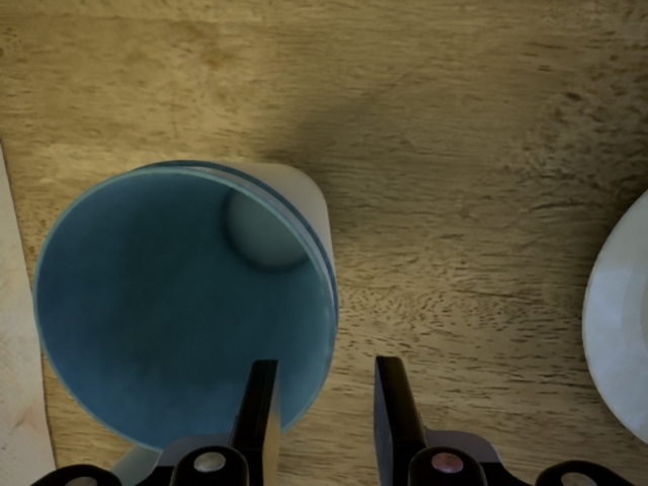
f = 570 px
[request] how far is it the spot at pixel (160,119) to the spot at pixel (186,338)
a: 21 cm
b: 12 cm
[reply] b
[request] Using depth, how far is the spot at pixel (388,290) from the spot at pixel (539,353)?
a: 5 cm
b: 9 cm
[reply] b
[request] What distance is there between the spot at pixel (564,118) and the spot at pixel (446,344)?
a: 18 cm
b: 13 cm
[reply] b
